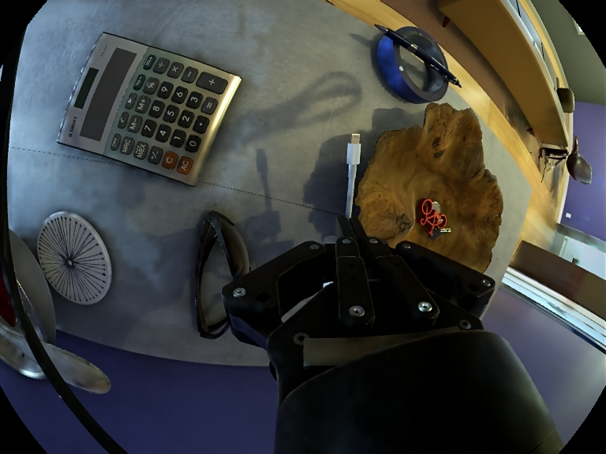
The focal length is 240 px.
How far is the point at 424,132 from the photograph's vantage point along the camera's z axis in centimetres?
19.5

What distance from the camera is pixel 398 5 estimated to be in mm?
840

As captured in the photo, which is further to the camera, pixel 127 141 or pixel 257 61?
pixel 257 61

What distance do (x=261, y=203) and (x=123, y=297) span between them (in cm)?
18.2

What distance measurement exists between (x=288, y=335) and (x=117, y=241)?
0.20 metres

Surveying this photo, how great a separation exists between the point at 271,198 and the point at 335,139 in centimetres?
8.5

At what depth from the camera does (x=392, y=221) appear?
214mm

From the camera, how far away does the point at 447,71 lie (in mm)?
195

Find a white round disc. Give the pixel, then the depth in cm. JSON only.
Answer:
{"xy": [65, 266], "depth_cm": 15.1}

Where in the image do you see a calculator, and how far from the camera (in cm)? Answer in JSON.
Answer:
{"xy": [123, 117], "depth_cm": 13.6}

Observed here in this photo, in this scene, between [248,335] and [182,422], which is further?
[182,422]

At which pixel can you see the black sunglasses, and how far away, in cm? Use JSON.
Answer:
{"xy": [222, 225], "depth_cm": 18.9}

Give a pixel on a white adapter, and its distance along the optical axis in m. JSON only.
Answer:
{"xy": [353, 146], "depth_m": 0.137}

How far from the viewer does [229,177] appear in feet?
0.65

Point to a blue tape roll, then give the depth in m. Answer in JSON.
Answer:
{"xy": [387, 64], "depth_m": 0.196}

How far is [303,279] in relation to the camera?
0.411 feet

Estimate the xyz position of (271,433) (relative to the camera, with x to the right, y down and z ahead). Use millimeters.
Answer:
(-37, 237, 194)

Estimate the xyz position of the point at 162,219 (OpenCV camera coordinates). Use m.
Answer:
(-0.127, -0.007, 0.187)

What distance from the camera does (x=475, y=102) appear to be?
1225mm

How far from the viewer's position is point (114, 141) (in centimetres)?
13.9

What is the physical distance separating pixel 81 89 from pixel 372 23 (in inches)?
51.90

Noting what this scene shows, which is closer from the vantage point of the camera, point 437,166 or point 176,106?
point 176,106
